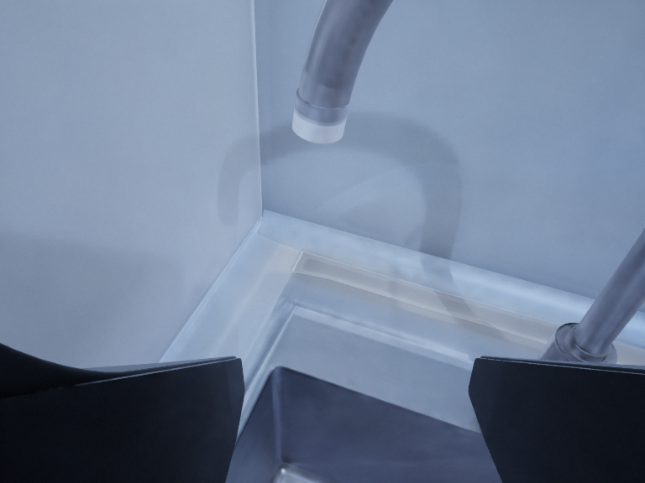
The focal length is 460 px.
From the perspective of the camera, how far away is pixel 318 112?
191 mm

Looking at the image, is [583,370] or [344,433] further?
[344,433]

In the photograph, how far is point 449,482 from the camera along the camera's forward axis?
45.2 cm

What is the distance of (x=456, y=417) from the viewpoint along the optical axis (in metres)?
0.395

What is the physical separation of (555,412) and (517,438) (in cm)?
1.7

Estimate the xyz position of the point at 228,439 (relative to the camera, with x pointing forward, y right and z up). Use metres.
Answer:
(0.096, -0.020, -0.041)

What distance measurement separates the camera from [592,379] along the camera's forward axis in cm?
6.4

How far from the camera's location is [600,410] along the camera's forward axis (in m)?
0.062

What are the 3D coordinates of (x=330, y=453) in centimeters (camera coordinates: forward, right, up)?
(49.7, 0.9, -22.8)

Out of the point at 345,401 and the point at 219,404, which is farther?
the point at 345,401

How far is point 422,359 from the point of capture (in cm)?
43.5

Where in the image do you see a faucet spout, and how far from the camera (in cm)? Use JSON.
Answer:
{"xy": [319, 113], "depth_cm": 19.1}

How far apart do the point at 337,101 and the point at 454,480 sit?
407 millimetres

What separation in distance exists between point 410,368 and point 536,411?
0.361m

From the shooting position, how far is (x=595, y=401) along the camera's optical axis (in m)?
0.064

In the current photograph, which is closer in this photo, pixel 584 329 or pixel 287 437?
pixel 584 329

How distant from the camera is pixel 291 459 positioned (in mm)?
539

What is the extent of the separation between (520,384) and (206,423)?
5.7cm
